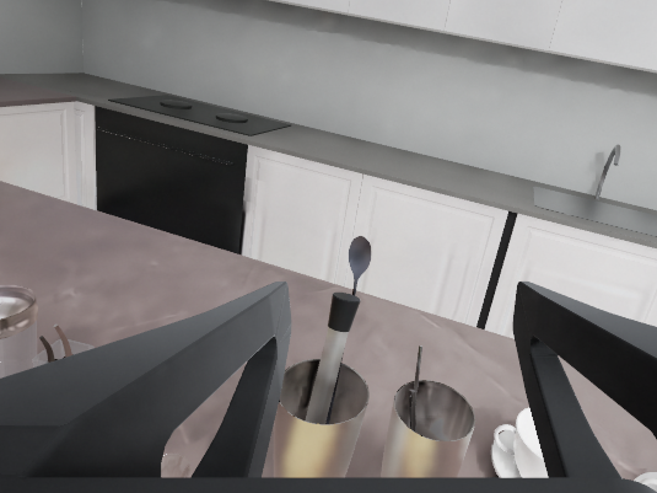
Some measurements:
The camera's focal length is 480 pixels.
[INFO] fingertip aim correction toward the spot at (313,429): left by 7.4 centimetres and down by 28.5 centimetres
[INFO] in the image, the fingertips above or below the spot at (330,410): above
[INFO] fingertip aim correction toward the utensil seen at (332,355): left by 6.4 centimetres and down by 26.3 centimetres
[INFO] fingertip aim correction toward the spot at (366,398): left by 2.8 centimetres and down by 29.7 centimetres
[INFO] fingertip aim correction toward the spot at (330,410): left by 6.8 centimetres and down by 32.8 centimetres
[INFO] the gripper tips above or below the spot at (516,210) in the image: below
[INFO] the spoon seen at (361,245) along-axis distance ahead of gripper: 36.4 centimetres
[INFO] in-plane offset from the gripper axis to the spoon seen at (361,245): left by 3.5 centimetres and down by 16.9 centimetres
